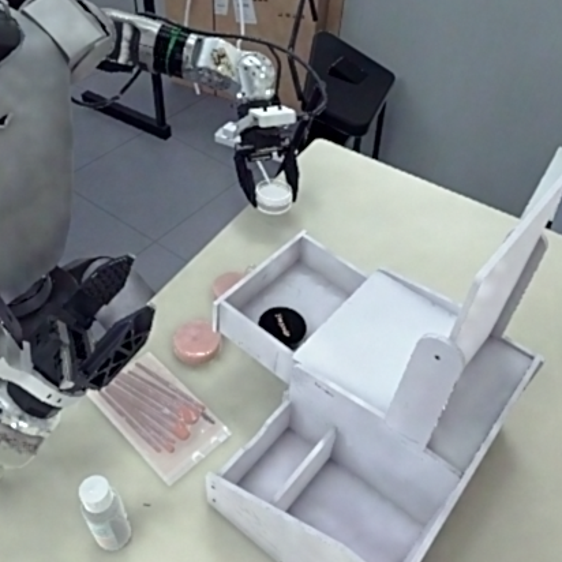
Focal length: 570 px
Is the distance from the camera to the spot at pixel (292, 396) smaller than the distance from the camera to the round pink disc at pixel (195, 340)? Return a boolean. True
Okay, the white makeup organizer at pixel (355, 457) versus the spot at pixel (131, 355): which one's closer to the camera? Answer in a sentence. Measured from the camera, the closer of the white makeup organizer at pixel (355, 457) and the spot at pixel (131, 355) is the spot at pixel (131, 355).
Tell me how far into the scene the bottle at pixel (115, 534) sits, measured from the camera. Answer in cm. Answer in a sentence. From the viewpoint of this photo, the bottle at pixel (115, 534) is 48.4 centimetres away.
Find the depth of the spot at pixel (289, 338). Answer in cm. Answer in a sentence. The spot at pixel (289, 338) has a depth from the camera of 58.2 centimetres.
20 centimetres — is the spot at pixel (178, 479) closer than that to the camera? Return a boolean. False
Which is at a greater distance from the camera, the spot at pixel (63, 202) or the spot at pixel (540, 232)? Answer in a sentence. Seen from the camera, of the spot at pixel (63, 202) and the spot at pixel (540, 232) the further one is the spot at pixel (63, 202).
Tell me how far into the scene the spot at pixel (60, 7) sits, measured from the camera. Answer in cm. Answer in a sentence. From the look of it, the spot at pixel (60, 7) is 57.5 centimetres from the camera.
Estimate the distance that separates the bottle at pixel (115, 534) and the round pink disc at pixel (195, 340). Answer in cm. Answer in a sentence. The distance from the bottle at pixel (115, 534) to the round pink disc at pixel (195, 340) is 23.4 centimetres.
